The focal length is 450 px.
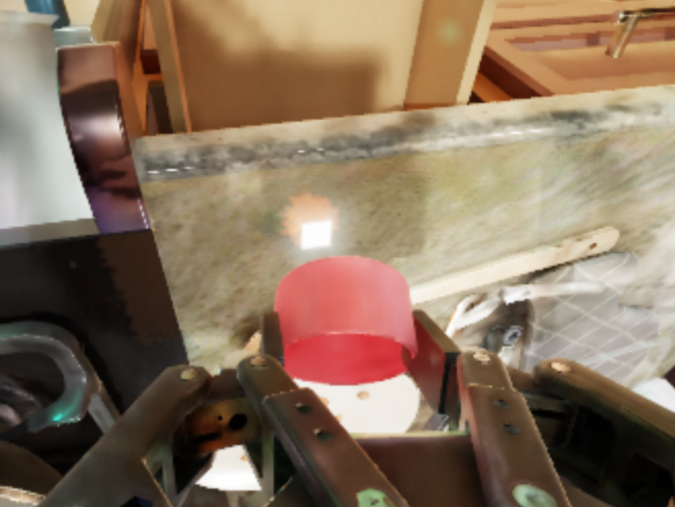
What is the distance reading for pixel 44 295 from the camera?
26.4cm

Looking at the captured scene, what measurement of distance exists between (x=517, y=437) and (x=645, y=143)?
0.992ft

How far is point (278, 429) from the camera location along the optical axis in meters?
0.088

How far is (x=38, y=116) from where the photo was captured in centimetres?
22.1

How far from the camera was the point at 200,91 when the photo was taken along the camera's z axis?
0.397m

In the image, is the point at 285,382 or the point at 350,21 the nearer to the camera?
the point at 285,382

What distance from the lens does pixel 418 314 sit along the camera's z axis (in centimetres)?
16.4

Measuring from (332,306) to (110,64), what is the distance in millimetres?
172

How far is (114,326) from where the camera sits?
0.299m

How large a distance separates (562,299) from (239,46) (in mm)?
346

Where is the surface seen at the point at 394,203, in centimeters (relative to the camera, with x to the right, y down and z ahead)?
(3.2, -3.0, 29.8)

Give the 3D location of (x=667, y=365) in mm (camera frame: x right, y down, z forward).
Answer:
(385, 140, 591)

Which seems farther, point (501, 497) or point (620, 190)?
point (620, 190)

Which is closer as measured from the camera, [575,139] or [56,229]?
[56,229]

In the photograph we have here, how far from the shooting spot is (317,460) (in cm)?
7.7

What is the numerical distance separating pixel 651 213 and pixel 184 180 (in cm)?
34.3

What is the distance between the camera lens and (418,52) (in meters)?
0.426

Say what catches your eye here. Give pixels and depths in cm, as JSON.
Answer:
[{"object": "measuring cup", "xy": [344, 345], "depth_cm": 19.3}, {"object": "grey oven mitt", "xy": [558, 326], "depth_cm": 43.8}]
